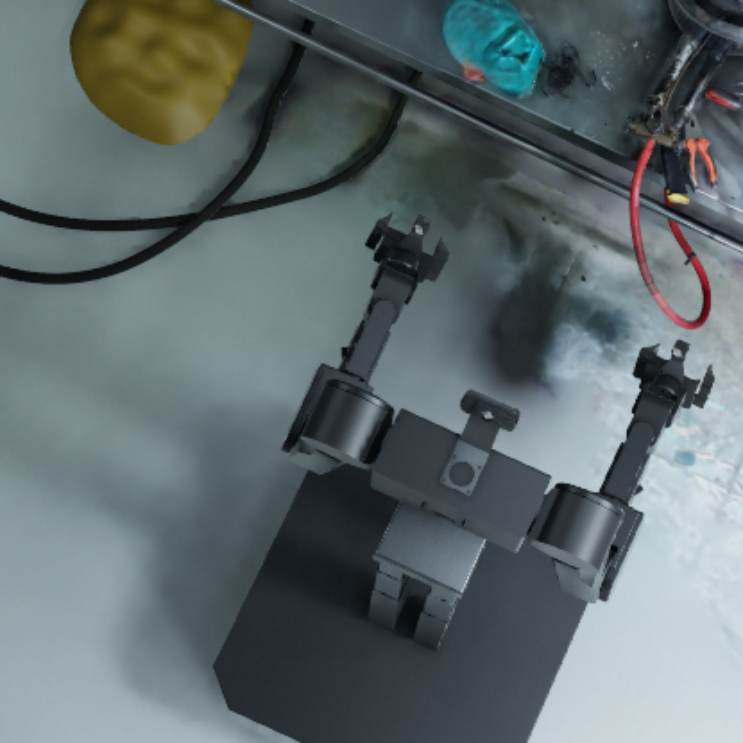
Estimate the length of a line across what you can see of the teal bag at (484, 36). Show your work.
Real size ≈ 22.2 cm
Endpoints: (444, 10), (537, 71)
Size in pixels = √((537 − 444)² + (71 − 10)²) = 111 px
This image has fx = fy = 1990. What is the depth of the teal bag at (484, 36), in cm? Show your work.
Depth = focal length × real size / size in pixels = 1990 × 22.2 / 111 = 398.0 cm
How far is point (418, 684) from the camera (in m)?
3.801
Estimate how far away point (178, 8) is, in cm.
432.2
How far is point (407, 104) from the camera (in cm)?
436.0
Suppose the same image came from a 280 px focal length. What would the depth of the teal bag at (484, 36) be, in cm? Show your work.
Depth = focal length × real size / size in pixels = 280 × 22.2 / 111 = 56.0 cm
